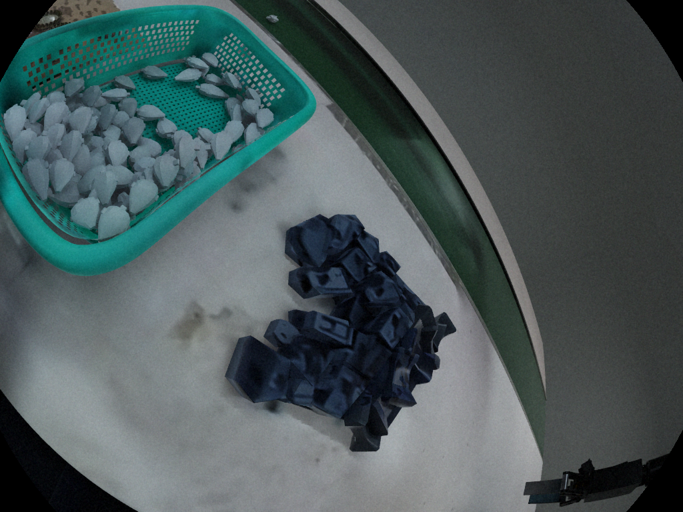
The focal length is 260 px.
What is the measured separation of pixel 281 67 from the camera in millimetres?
178

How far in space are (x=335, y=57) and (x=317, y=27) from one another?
128 mm

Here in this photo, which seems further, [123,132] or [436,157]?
[436,157]

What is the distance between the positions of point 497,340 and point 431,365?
0.46m

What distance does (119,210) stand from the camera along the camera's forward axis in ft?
0.27

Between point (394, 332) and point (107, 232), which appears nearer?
point (107, 232)

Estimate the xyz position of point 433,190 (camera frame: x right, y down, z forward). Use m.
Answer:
(0.186, -0.133, 0.503)

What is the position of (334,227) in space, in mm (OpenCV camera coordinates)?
(-6, -23, 210)

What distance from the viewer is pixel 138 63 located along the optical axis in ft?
0.41

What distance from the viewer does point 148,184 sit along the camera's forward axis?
3.89 inches

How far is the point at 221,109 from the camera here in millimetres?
184

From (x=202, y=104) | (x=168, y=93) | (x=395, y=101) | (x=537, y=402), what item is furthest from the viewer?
(x=537, y=402)

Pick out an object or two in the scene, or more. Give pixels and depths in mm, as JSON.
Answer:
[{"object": "green basket", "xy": [79, 255], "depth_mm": 57}]

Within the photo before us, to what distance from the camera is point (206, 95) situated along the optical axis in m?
0.17

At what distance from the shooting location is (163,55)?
0.14 meters

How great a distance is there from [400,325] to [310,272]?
0.285 feet

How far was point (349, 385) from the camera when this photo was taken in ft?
0.52

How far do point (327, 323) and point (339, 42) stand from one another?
2.127 feet
